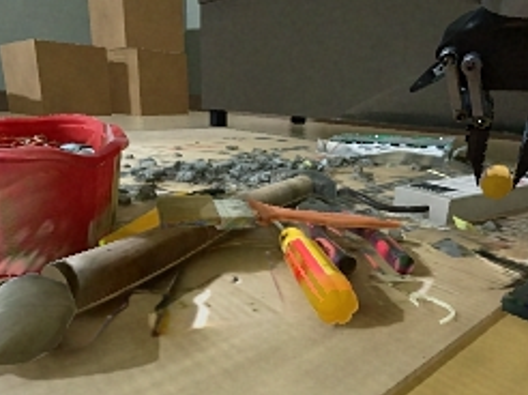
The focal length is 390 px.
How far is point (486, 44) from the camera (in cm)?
22.2
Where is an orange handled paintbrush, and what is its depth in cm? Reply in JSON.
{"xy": [243, 213], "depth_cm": 28.1}
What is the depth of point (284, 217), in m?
0.295
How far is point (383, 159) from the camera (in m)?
0.728
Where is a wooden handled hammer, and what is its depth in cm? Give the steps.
Pixel: (164, 247)
Opposite edges: (129, 236), (144, 278)
Size in pixels = sqrt((144 - 129)^2 + (278 - 236)^2) = 45 px
Real size ≈ 2.7 cm
Distance = focal length * real size / size in pixels = 390 * 2.7 / 45 = 23.4 cm
